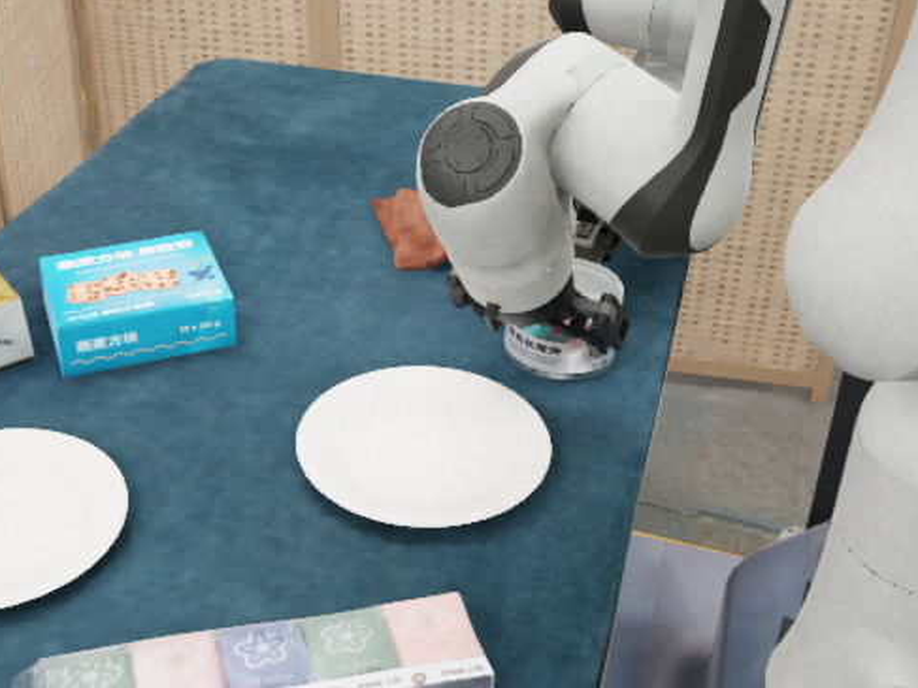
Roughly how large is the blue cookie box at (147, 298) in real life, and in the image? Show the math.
Real size ≈ 16.2 cm
Endpoints: (49, 318), (225, 283)
Size in pixels = sqrt((225 - 49)^2 + (318 - 283)^2) = 179 px
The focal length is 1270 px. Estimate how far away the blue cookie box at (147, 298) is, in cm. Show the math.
Distance = focal length * real size / size in pixels = 1270 * 16.2 / 179 = 114.9 cm
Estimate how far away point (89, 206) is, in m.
1.421
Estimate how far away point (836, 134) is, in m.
2.040
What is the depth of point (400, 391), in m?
1.097
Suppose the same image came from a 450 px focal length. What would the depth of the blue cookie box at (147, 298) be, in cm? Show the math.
Distance = focal length * real size / size in pixels = 450 * 16.2 / 179 = 40.7 cm
